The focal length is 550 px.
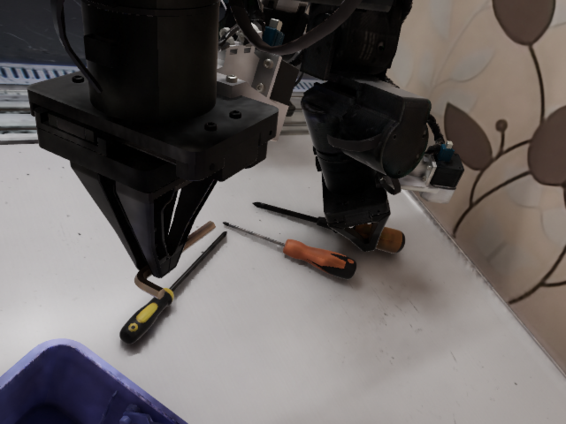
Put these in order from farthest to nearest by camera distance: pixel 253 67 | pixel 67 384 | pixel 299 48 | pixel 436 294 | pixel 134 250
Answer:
pixel 436 294
pixel 67 384
pixel 253 67
pixel 134 250
pixel 299 48

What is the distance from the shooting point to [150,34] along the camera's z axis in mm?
213

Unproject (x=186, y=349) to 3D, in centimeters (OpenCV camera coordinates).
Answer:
(-8.1, 11.5, 45.8)

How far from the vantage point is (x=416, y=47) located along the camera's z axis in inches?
32.96

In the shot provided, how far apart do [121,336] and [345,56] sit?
302 mm

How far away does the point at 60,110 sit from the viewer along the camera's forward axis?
244 millimetres

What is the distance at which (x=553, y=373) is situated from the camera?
0.637m

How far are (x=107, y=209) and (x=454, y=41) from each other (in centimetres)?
66.0

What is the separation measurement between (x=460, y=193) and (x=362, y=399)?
412mm

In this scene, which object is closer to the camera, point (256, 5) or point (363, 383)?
point (256, 5)

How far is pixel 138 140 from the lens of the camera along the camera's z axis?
0.740 feet

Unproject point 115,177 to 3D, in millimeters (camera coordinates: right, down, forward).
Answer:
(-74, -15, 241)

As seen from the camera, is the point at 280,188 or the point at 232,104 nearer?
the point at 232,104

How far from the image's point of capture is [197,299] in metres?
0.498

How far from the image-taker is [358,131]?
0.480 m

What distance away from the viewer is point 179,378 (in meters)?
0.437

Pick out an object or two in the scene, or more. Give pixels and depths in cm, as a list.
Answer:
- orange screwdriver [318,259]: 57.8 cm
- hex key [155,291]: 28.5 cm

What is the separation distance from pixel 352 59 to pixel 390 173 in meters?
0.109
